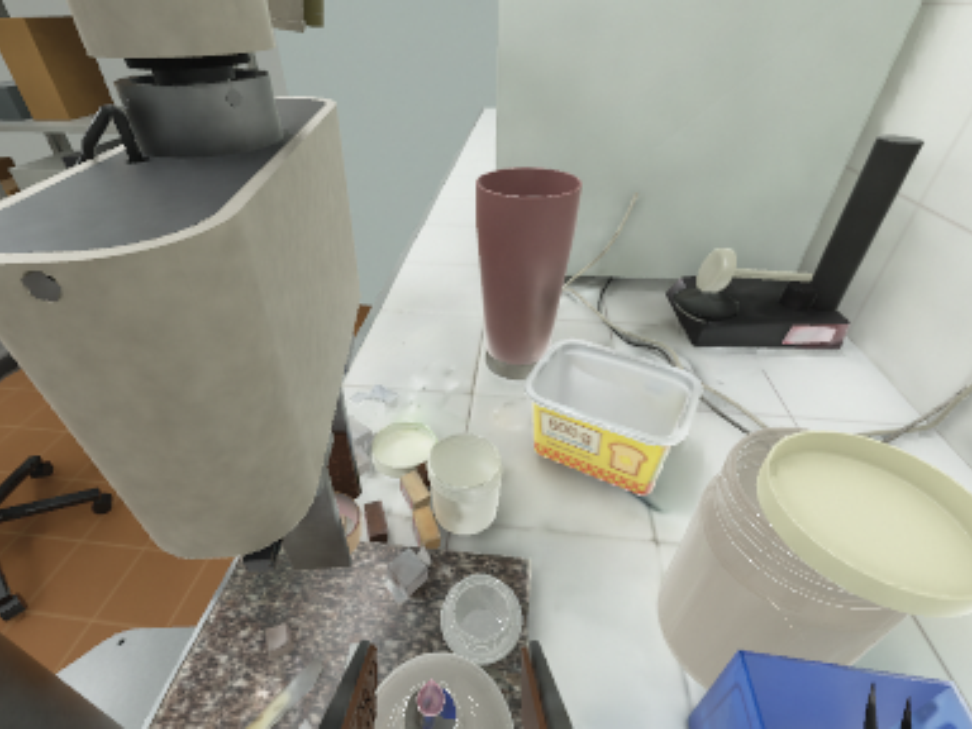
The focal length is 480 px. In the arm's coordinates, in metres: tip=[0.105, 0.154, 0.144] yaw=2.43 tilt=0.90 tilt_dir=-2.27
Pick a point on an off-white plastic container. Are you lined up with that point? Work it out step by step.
Off-white plastic container: pixel (467, 469)
Spot straight below the gripper: below the picture
Error right in the picture ≈ 0.007 m
Error up in the picture ≈ 0.196 m
Picture right, in the arm's axes = (cos(yaw), sin(yaw)) = (cos(2.43), sin(2.43)) = (-0.757, 0.653)
Picture up, in the arm's axes = (-sin(yaw), cos(yaw)) = (-0.653, -0.757)
Move = error right · picture right + error up · picture up = 0.007 · (-0.757, 0.653) + 0.196 · (-0.653, -0.757) = (-0.133, -0.144) m
Target = tip + move = (0.105, 0.154) + (-0.133, -0.144) = (-0.028, 0.010) m
Length of the move = √((-0.133)² + (-0.144)²) = 0.196 m
Lined up (within 0.02 m)? 0.196 ≥ 0.02, so no
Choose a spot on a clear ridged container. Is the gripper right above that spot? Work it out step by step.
Clear ridged container: pixel (497, 626)
Spot straight below the gripper: below the picture
Error right in the picture ≈ 0.025 m
Error up in the picture ≈ 0.073 m
Picture right, in the arm's axes = (cos(yaw), sin(yaw)) = (cos(2.43), sin(2.43)) = (-0.757, 0.653)
Picture up, in the arm's axes = (-sin(yaw), cos(yaw)) = (-0.653, -0.757)
Move = error right · picture right + error up · picture up = 0.025 · (-0.757, 0.653) + 0.073 · (-0.653, -0.757) = (-0.067, -0.039) m
Target = tip + move = (0.105, 0.154) + (-0.067, -0.039) = (0.038, 0.115) m
Length of the move = √((-0.067)² + (-0.039)²) = 0.078 m
Lined up (within 0.02 m)? 0.078 ≥ 0.02, so no
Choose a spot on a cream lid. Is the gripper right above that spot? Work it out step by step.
Cream lid: pixel (884, 527)
Spot straight below the gripper: below the picture
Error right in the picture ≈ 0.183 m
Error up in the picture ≈ 0.052 m
Picture right, in the arm's axes = (cos(yaw), sin(yaw)) = (cos(2.43), sin(2.43)) = (-0.757, 0.653)
Picture up, in the arm's axes = (-sin(yaw), cos(yaw)) = (-0.653, -0.757)
Move = error right · picture right + error up · picture up = 0.183 · (-0.757, 0.653) + 0.052 · (-0.653, -0.757) = (-0.172, 0.080) m
Target = tip + move = (0.105, 0.154) + (-0.172, 0.080) = (-0.067, 0.234) m
Length of the move = √((-0.172)² + 0.080²) = 0.190 m
Lined up (within 0.02 m)? 0.190 ≥ 0.02, so no
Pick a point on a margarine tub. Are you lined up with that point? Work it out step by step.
Margarine tub: pixel (621, 441)
Spot straight below the gripper: below the picture
Error right in the picture ≈ 0.124 m
Error up in the picture ≈ 0.186 m
Picture right, in the arm's axes = (cos(yaw), sin(yaw)) = (cos(2.43), sin(2.43)) = (-0.757, 0.653)
Picture up, in the arm's axes = (-sin(yaw), cos(yaw)) = (-0.653, -0.757)
Move = error right · picture right + error up · picture up = 0.124 · (-0.757, 0.653) + 0.186 · (-0.653, -0.757) = (-0.215, -0.060) m
Target = tip + move = (0.105, 0.154) + (-0.215, -0.060) = (-0.110, 0.094) m
Length of the move = √((-0.215)² + (-0.060)²) = 0.223 m
Lined up (within 0.02 m)? 0.223 ≥ 0.02, so no
